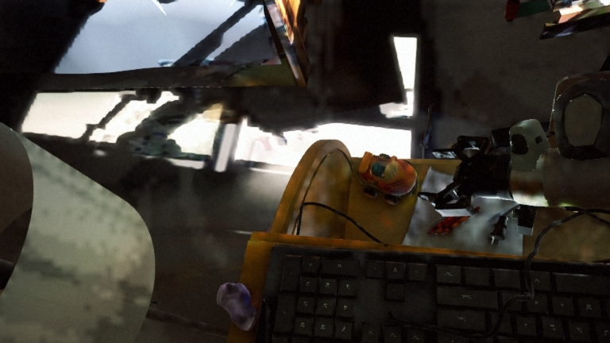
**The orange toy car at (389, 171) — depth? I need it in meters. Number only.**
0.852

**Tell me which of the spot at pixel (501, 140) and the spot at pixel (422, 204) is more distant from the lens.**
spot at pixel (501, 140)

**Which one is farther, camera-wise: the spot at pixel (342, 175) or the spot at pixel (600, 173)?**
spot at pixel (342, 175)

**the spot at pixel (40, 161) vs the spot at pixel (436, 234), which is further away**
spot at pixel (436, 234)

**i need the depth for the spot at pixel (87, 212)
I need it in meters. Number only.**
0.493

